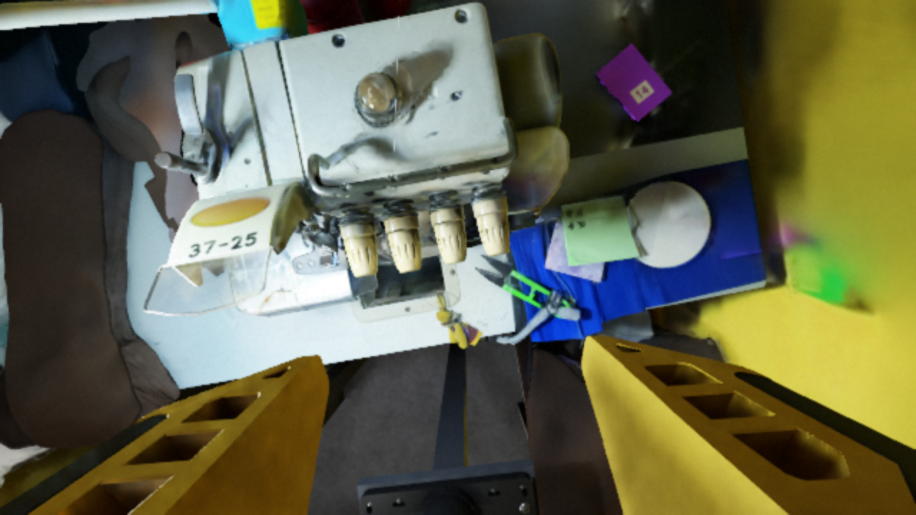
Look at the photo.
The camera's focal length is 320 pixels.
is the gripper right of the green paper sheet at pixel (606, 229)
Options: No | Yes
No
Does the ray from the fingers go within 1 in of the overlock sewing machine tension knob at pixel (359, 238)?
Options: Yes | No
No
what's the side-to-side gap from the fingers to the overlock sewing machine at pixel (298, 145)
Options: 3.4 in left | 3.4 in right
3.4 in left
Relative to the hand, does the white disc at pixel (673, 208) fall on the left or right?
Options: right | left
right
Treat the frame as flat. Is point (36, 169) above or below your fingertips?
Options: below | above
above
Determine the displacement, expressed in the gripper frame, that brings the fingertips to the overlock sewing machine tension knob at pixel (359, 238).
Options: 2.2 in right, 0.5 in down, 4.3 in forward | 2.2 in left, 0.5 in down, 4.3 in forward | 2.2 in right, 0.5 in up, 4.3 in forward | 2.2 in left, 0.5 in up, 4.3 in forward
2.2 in left, 0.5 in down, 4.3 in forward
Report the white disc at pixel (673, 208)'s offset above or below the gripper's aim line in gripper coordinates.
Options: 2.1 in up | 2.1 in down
2.1 in down
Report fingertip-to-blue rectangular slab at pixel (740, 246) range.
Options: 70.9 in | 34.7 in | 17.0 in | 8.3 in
17.0 in
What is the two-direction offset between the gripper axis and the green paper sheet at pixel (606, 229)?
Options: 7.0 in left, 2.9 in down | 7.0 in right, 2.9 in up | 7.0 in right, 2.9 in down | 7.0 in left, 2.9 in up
7.0 in right, 2.9 in down
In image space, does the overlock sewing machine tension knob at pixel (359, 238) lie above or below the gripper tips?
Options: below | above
above
